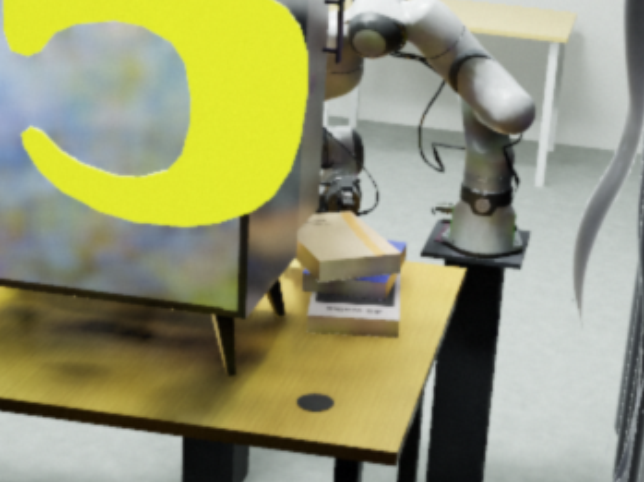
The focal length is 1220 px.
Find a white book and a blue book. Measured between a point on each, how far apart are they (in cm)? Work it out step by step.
White book: at (382, 314), depth ≈ 229.9 cm
Blue book: at (382, 289), depth ≈ 235.7 cm
Difference across the image ≈ 4.5 cm
Depth difference = 235.7 - 229.9 = 5.8 cm
Straight-line distance = √(difference across the image² + depth difference²) = √(4.5² + 5.8²) = 7.3 cm
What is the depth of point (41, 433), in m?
3.264
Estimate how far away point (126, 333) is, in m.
2.200
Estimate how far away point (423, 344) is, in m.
2.276
